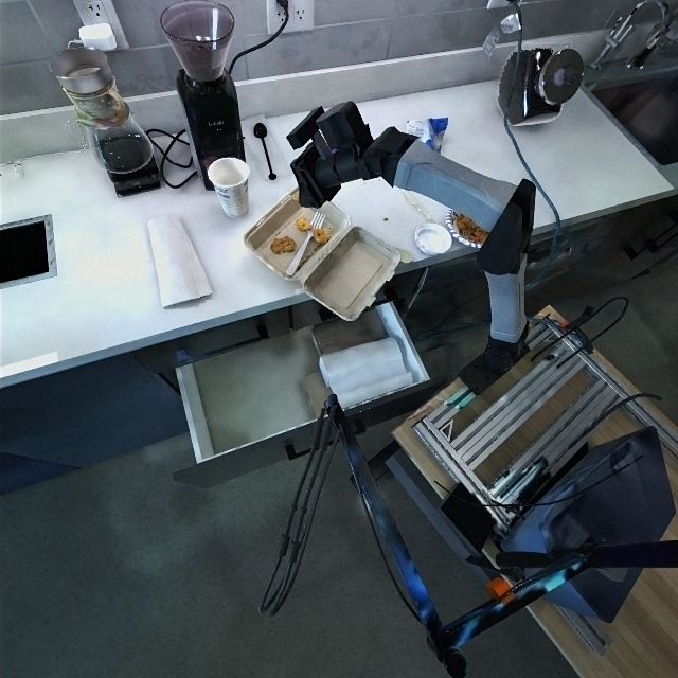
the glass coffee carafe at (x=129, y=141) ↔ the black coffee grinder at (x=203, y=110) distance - 8.6 inches.
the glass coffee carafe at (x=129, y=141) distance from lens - 34.5 inches.
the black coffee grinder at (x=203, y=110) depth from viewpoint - 31.2 inches.
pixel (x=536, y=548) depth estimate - 26.4 inches.
